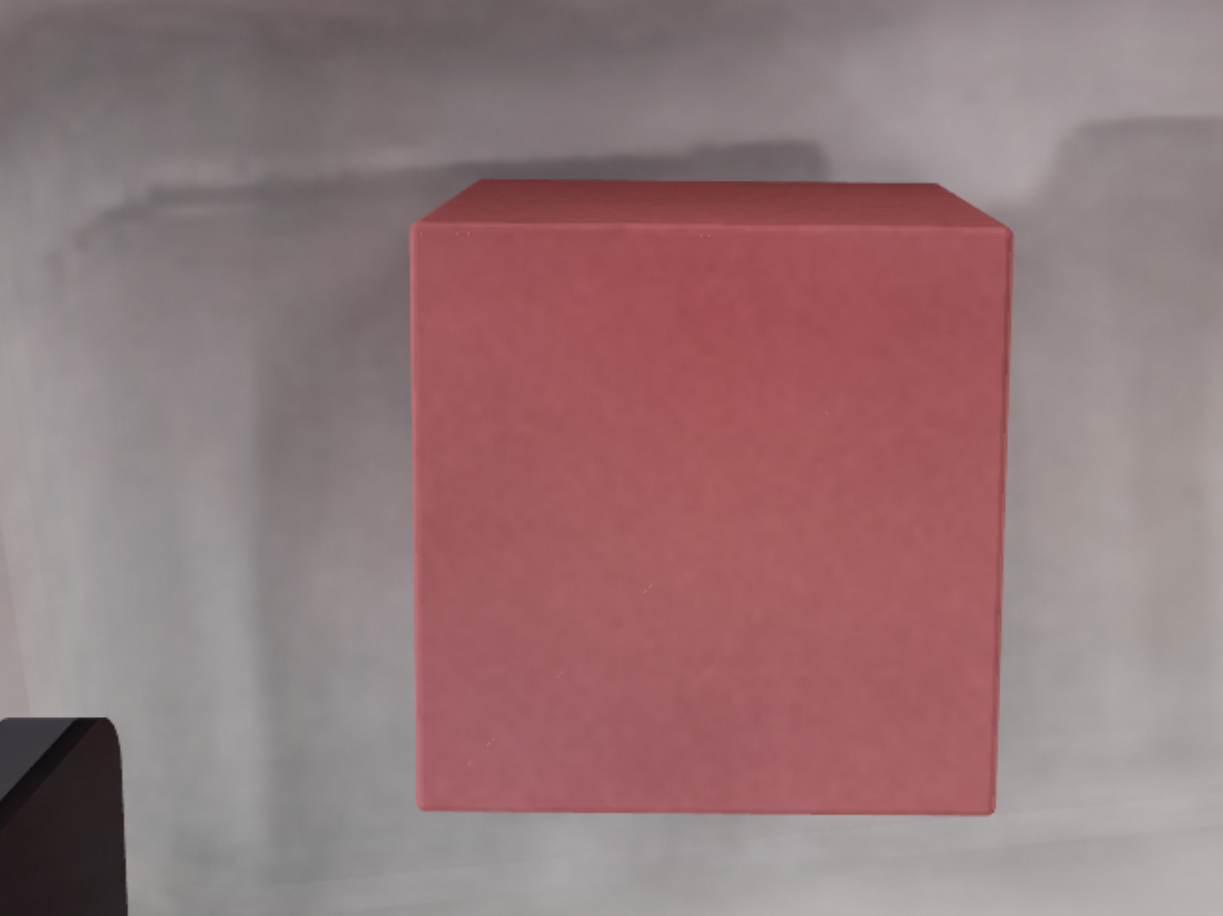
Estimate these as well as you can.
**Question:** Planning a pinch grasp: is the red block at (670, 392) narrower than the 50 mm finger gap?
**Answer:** Nope.

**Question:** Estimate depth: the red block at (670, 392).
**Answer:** The red block at (670, 392) sits about 0.216 m away.

